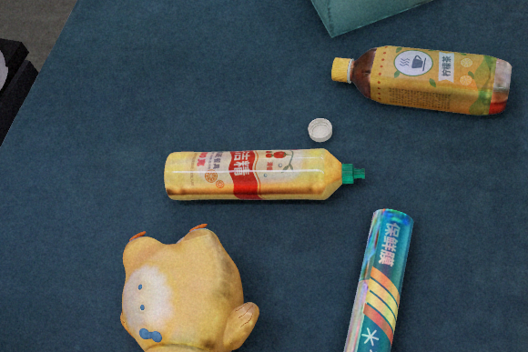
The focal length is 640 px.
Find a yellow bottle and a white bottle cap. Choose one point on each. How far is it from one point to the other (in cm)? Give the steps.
Yellow bottle: pixel (185, 171), depth ≈ 74.9 cm
White bottle cap: pixel (321, 125), depth ≈ 81.2 cm
Offset in the image plane ≈ 17.5 cm
Depth offset = 81.2 - 74.9 = 6.3 cm
Straight-line distance = sqrt(offset in the image plane^2 + depth offset^2) = sqrt(17.5^2 + 6.3^2) = 18.6 cm
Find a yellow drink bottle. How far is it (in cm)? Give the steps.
Pixel: (484, 75)
Opposite edges: (347, 68), (509, 88)
Size in the image = sqrt((509 - 347)^2 + (88 - 68)^2) = 163 px
Actual size ≈ 18.9 cm
Distance = focal length * actual size / size in the image = 640 * 18.9 / 163 = 74.2 cm
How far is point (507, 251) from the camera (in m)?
0.682
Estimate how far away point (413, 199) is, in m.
0.735
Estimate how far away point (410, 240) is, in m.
0.684
